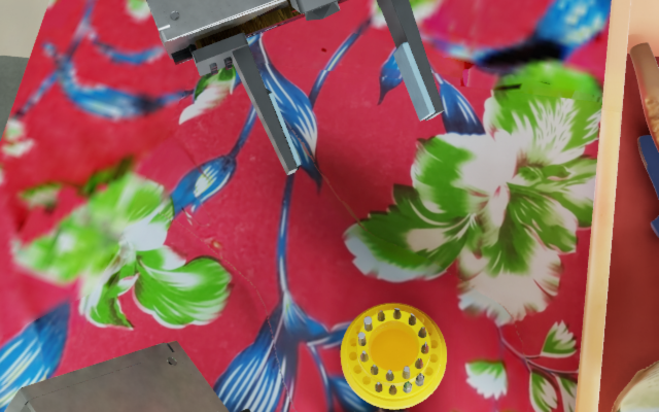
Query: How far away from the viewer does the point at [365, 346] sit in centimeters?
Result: 47.9
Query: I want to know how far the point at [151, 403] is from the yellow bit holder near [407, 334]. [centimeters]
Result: 16.1
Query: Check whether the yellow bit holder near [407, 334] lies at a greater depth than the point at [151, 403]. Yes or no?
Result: yes
